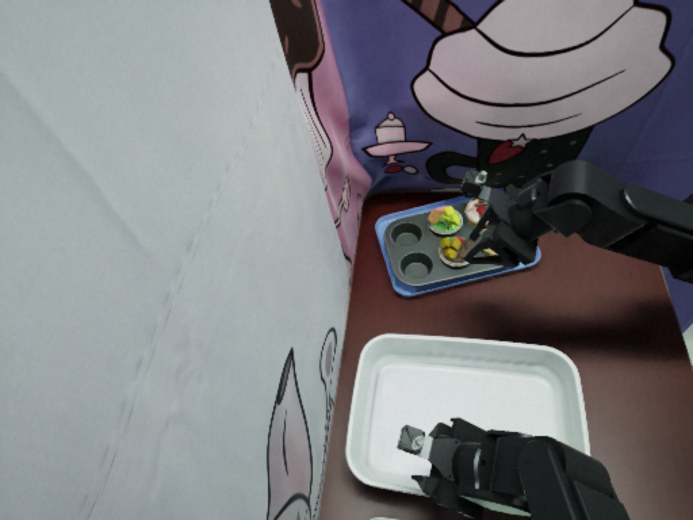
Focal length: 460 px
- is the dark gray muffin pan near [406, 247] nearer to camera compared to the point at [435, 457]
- No
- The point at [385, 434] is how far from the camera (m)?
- Around 0.782 m
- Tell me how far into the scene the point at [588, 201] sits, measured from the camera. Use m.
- Around 0.527 m
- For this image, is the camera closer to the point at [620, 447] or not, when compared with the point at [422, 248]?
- Yes
